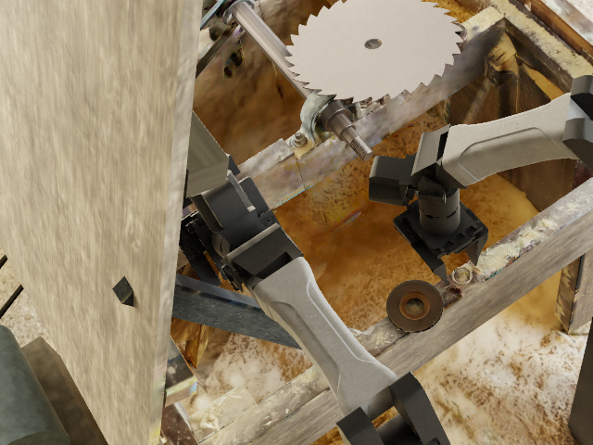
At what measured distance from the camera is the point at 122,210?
1.037 meters

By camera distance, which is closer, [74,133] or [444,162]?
[74,133]

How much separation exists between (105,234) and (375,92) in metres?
0.648

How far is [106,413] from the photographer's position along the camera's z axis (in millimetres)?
1398

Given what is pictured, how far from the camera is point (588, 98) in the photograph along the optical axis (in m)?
1.139

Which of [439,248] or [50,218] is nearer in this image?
[50,218]

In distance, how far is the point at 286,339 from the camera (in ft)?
4.518

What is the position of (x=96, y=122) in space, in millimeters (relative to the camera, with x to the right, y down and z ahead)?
(-204, -102, 1016)

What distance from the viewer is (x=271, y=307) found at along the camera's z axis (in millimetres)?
1052

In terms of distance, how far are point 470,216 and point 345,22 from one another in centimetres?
49.4

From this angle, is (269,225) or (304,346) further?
(269,225)

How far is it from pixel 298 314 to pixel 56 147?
367 millimetres

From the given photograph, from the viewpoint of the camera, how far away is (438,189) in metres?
1.289

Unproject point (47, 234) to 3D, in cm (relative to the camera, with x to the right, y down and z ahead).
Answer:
(-33.8, 1.6, 135.1)

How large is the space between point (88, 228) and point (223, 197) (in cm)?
17.6

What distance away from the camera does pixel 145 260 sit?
3.358 ft

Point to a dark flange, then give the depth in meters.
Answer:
(424,297), 1.499 meters

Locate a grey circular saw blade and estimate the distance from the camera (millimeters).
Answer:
[349, 26], 1754 millimeters

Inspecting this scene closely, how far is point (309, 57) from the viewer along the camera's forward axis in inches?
67.31
